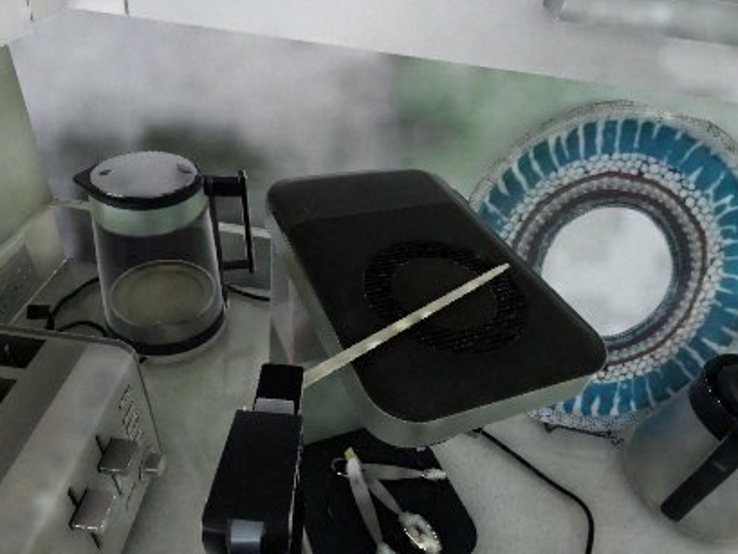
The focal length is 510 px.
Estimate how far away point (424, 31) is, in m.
0.254
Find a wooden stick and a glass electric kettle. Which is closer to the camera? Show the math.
Wooden stick: at (332, 363), depth ≈ 28.8 cm
Glass electric kettle: at (138, 199), depth ≈ 57.2 cm
Comparison: 28.8 < 57.2
Closer: wooden stick
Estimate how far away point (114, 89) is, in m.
0.688
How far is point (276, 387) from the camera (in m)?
0.244
